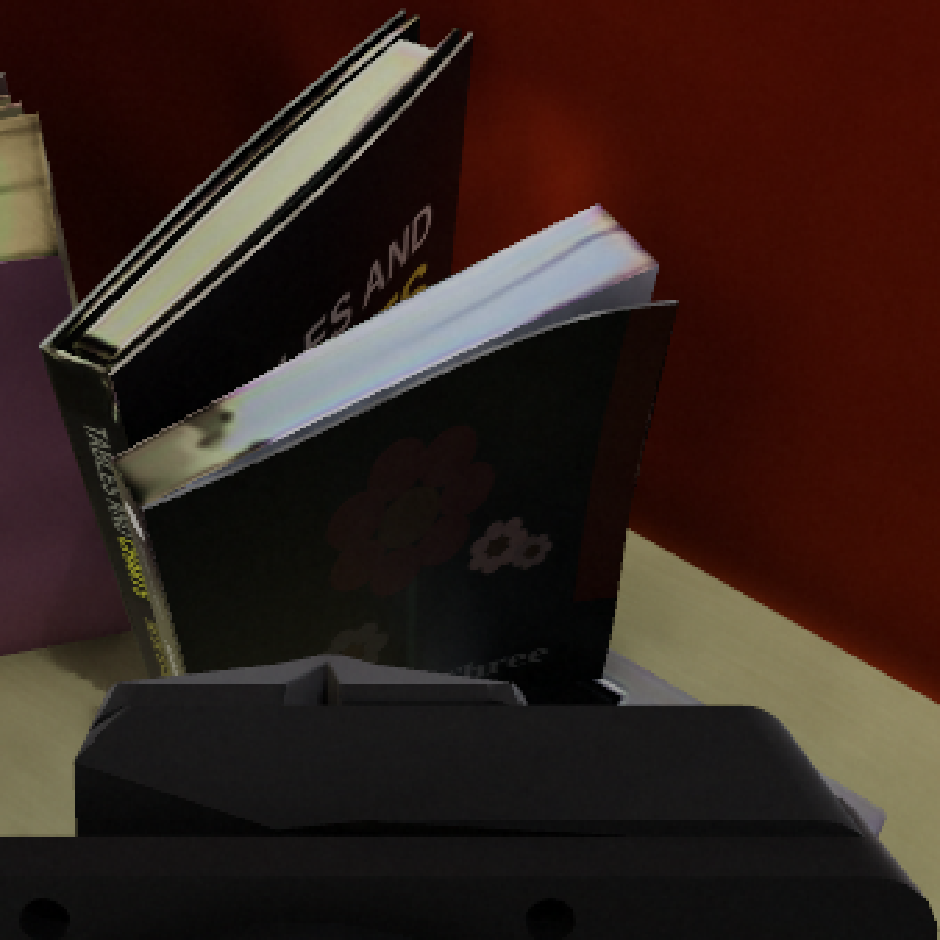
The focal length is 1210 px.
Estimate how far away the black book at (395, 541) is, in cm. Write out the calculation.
True size ≈ 14.8 cm
Opposite edges: (166, 656), (653, 413)
Apparent size = √((653 - 166)² + (656 - 413)²) = 544 px
Distance from the camera = focal length × true size / apparent size = 1210 × 14.8 / 544 = 32.9 cm
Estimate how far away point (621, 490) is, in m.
0.359
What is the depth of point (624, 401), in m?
0.324
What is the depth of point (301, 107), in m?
0.311
